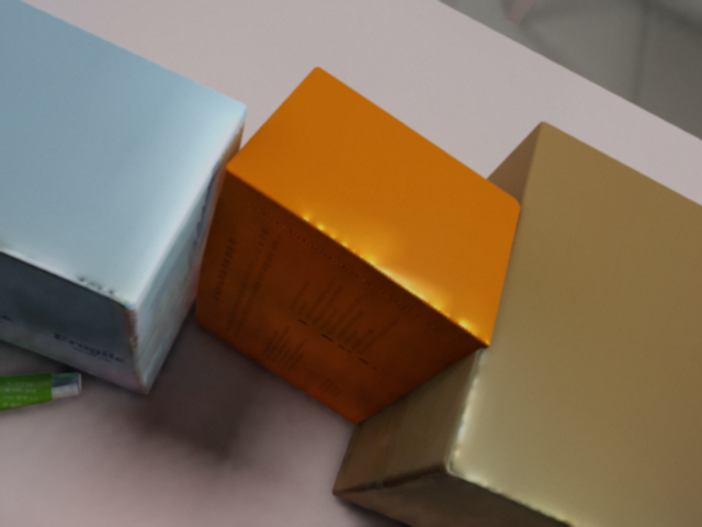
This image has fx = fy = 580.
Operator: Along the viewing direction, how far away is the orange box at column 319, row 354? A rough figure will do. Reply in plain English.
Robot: The depth at the orange box at column 319, row 354 is 51 cm.
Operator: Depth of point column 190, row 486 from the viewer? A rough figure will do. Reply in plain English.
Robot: The depth of point column 190, row 486 is 54 cm.
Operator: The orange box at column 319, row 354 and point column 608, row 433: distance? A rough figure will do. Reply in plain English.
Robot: The Euclidean distance from the orange box at column 319, row 354 to point column 608, row 433 measures 24 cm.
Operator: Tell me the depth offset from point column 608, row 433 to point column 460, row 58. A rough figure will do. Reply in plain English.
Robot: The offset in depth of point column 460, row 58 relative to point column 608, row 433 is 51 cm.
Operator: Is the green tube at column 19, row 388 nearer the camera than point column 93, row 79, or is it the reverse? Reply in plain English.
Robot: The green tube at column 19, row 388 and point column 93, row 79 differ in depth, and the closer of them is point column 93, row 79.
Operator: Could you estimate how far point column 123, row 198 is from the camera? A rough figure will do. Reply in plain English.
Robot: Judging by eye, point column 123, row 198 is 34 cm from the camera.
